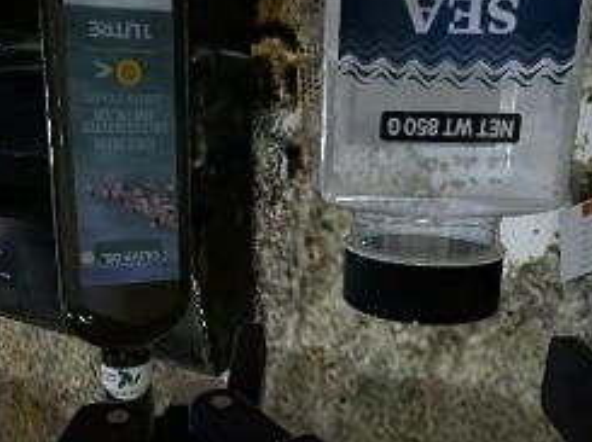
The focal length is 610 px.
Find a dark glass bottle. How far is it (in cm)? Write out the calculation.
Location: (100, 35)
Edges: (48, 150), (188, 147)
Apparent size = √((188 - 48)² + (150 - 147)²) = 140 px
True size ≈ 7.1 cm
Distance = focal length · true size / apparent size = 610 · 7.1 / 140 = 30.9 cm
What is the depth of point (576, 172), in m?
0.433
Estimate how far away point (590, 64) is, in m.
0.416
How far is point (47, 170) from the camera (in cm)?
62.9
